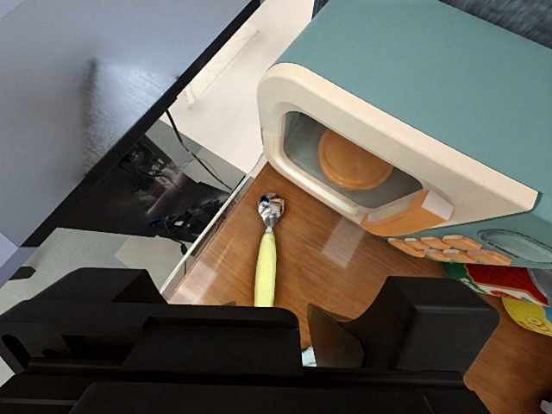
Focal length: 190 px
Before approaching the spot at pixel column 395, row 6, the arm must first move 3.1 inches to the right and 7.9 inches up.
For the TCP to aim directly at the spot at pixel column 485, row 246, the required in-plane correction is 6.1 inches to the right and 2.0 inches up.
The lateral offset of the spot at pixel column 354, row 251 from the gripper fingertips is 3.9 inches to the right.
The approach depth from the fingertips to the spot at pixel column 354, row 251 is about 3.6 inches.
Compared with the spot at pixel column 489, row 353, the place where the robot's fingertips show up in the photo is higher.
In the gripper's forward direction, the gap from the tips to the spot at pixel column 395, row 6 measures 2.1 inches.
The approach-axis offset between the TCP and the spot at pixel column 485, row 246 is 0.4 inches.
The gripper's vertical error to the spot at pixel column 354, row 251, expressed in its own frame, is 0.4 inches down.
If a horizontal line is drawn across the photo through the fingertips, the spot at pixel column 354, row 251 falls above it.
